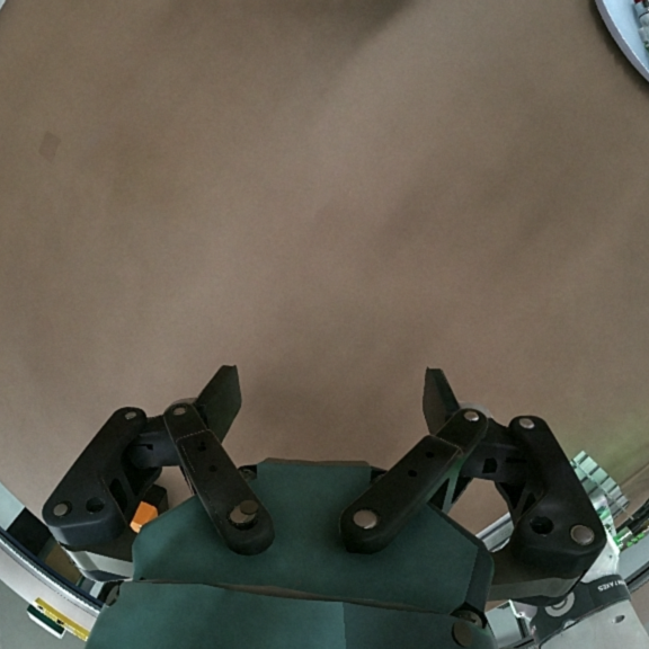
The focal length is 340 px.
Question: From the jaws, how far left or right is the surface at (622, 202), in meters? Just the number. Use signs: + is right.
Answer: +0.249

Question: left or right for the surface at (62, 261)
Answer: left

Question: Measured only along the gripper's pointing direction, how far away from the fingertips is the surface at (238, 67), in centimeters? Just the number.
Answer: 10.5

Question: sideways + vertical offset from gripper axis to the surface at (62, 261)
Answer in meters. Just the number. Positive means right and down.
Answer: -0.273, -0.053

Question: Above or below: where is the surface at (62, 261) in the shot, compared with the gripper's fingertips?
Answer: above

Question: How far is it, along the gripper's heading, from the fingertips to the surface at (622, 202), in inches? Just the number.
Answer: 4.1

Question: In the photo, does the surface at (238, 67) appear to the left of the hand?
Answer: yes

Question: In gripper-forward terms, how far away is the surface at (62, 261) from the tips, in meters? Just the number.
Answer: 0.107

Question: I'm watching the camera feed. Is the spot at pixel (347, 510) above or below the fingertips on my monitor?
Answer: below

